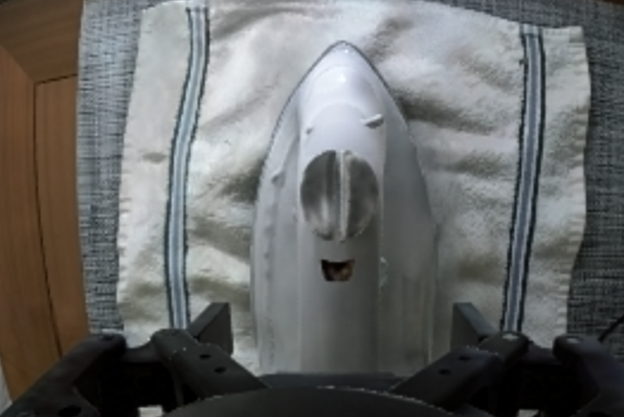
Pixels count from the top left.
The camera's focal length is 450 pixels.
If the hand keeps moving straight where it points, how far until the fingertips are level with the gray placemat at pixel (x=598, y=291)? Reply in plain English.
That'd be 0.113 meters.
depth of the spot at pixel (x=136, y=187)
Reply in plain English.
It's 0.278 meters away.
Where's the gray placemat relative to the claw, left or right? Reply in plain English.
Going by the photo, right.
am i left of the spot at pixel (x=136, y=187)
nope
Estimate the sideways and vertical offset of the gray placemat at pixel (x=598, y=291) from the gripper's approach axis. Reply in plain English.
It's 0.189 meters to the right and 0.024 meters down in the gripper's frame.
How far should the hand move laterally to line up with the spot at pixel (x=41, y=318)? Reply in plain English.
Something like 0.244 meters to the left.
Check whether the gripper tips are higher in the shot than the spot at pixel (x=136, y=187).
Nope.
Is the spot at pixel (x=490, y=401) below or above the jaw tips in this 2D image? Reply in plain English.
The spot at pixel (x=490, y=401) appears below the jaw tips in the 2D image.
